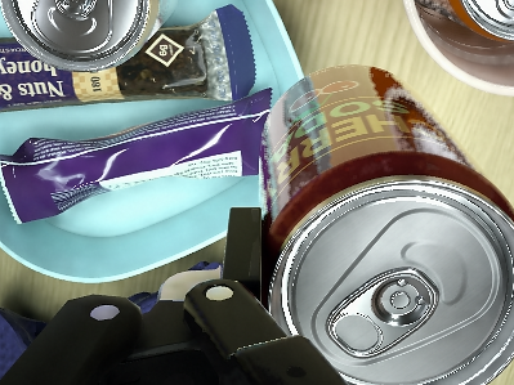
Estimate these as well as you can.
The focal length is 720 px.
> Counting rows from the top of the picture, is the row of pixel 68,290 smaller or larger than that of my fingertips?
Larger.
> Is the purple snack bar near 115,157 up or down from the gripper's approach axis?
Down.
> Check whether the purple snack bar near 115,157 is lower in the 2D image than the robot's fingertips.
No.
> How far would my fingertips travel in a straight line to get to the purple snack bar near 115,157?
About 8.2 in.
